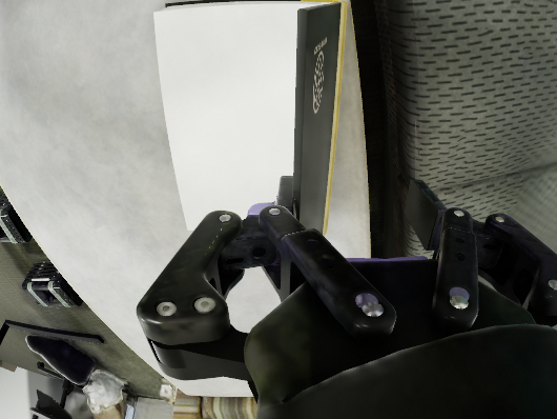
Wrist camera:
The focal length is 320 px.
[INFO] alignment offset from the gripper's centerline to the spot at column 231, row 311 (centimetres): left: 14 and down: 34
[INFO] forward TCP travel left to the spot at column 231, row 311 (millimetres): 221
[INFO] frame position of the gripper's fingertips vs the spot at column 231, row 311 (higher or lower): higher
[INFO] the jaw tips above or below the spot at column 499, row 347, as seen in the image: above
